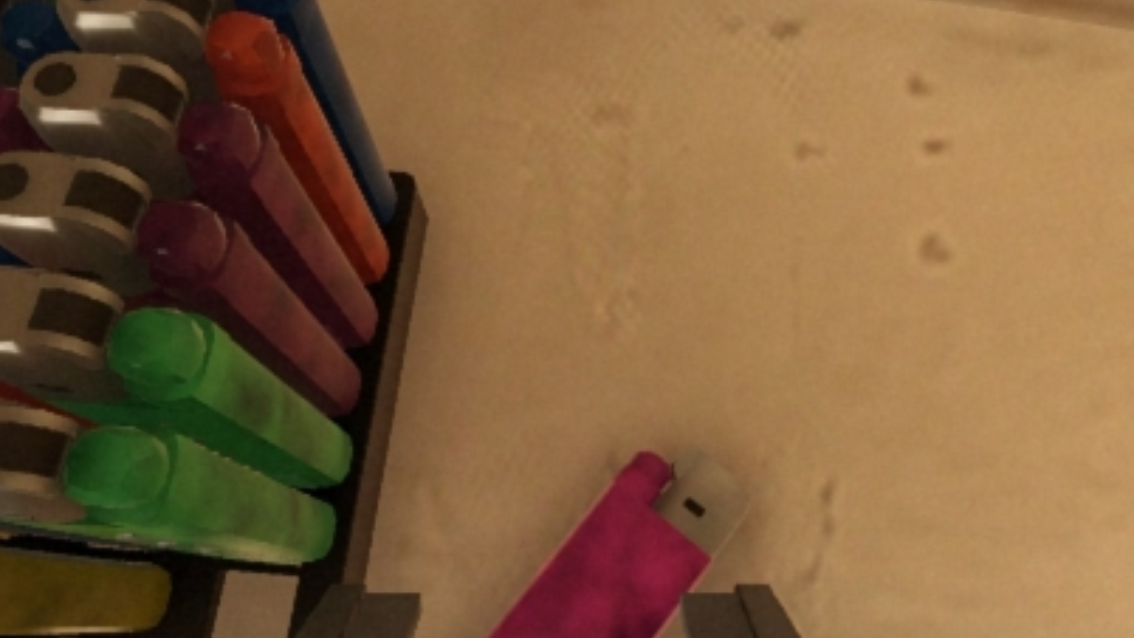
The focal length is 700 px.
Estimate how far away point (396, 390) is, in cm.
14.5
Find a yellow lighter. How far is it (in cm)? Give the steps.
Location: (35, 594)
Edges: (9, 548), (9, 634)
Size in the image = 634 − 548 = 86 px
Actual size ≈ 1.1 cm
Depth = focal length × actual size ÷ size in the image = 700 × 1.1 ÷ 86 = 9.0 cm
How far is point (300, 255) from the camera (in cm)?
10.2
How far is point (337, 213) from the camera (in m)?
0.116
